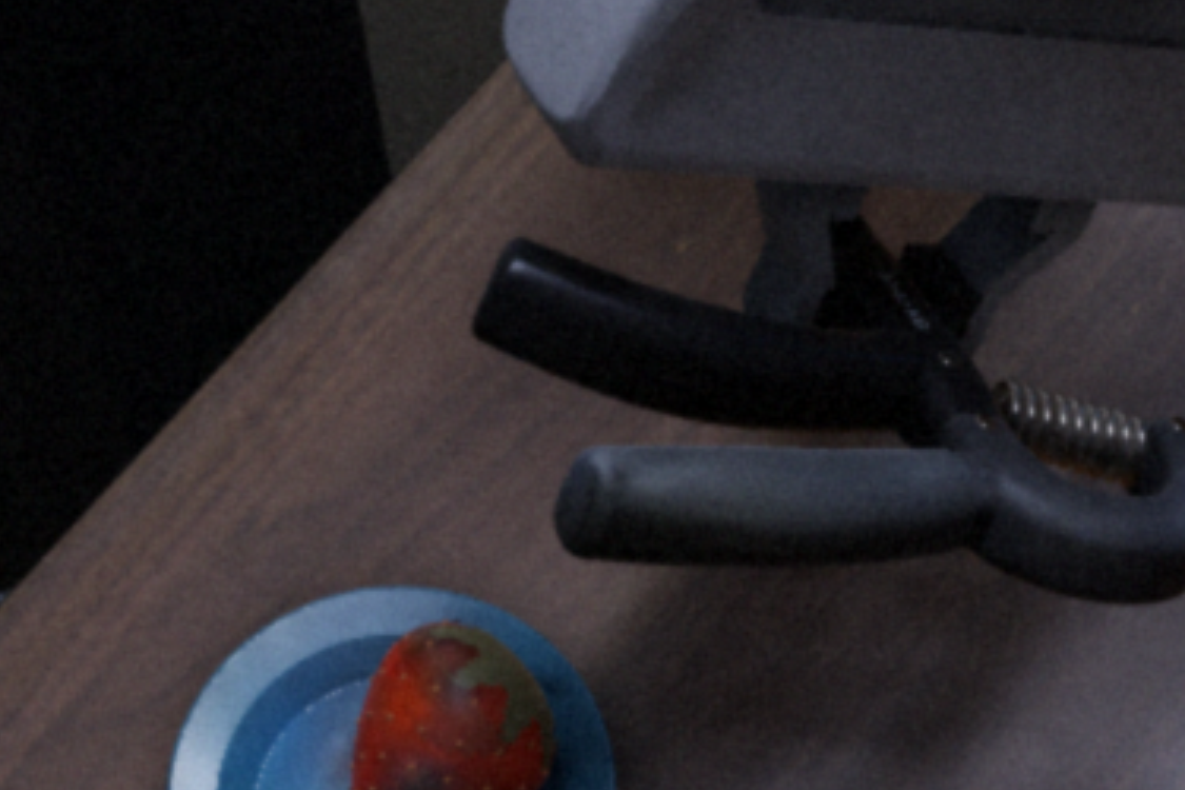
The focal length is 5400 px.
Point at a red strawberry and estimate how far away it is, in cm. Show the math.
Pixel: (418, 750)
Edges: (360, 714), (552, 738)
Span in pixels = sqrt((552 - 360)**2 + (738 - 714)**2) = 193 px
Physical span ~ 4.2 cm
Depth = focal length * physical span / span in pixels = 5400 * 4.2 / 193 = 117.5 cm
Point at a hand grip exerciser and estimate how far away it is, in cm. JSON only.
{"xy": [785, 510], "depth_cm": 101.0}
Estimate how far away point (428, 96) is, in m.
2.282
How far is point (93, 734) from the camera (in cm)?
121.0
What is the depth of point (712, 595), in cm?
121.7
